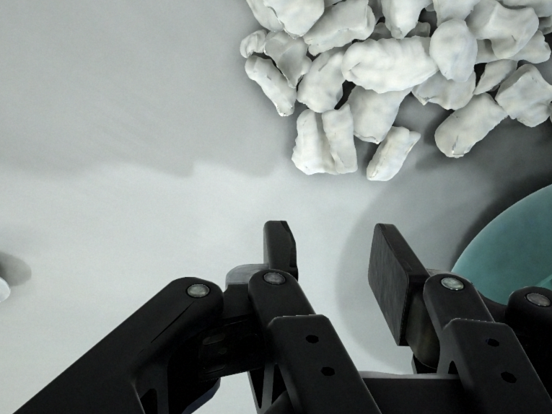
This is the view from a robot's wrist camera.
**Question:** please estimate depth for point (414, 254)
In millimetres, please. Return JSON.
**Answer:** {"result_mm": 149}

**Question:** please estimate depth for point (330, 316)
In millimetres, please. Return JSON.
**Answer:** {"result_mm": 288}

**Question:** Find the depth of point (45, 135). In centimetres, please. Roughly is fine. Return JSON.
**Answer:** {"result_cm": 21}

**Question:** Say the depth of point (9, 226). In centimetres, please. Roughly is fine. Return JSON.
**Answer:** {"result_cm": 24}

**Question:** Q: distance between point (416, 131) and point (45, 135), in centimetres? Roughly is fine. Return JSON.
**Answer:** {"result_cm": 16}

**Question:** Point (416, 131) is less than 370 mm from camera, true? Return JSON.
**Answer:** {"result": true}

